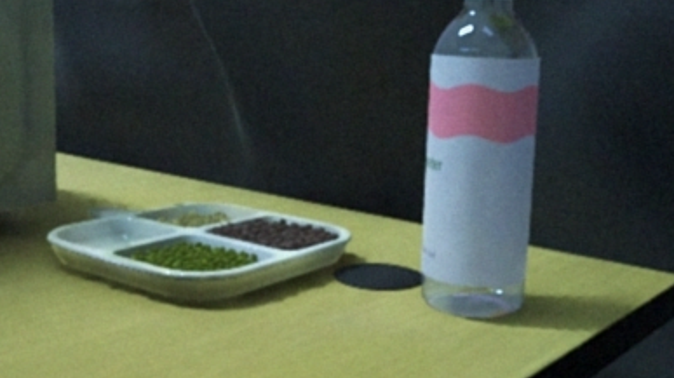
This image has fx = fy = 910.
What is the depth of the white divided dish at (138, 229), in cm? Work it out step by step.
Actual size ≈ 18.7 cm
Edges: (54, 250), (344, 250)
Apparent size = 344 − 54 = 290 px
Depth = focal length × actual size / apparent size = 910 × 18.7 / 290 = 58.7 cm
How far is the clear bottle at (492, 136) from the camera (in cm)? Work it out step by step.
Actual size ≈ 5.9 cm
Edges: (428, 133), (534, 138)
Apparent size = √((534 − 428)² + (138 − 133)²) = 106 px
Depth = focal length × actual size / apparent size = 910 × 5.9 / 106 = 50.7 cm
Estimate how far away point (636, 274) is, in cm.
62.7
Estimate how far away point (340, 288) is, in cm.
57.2
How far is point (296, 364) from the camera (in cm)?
44.4
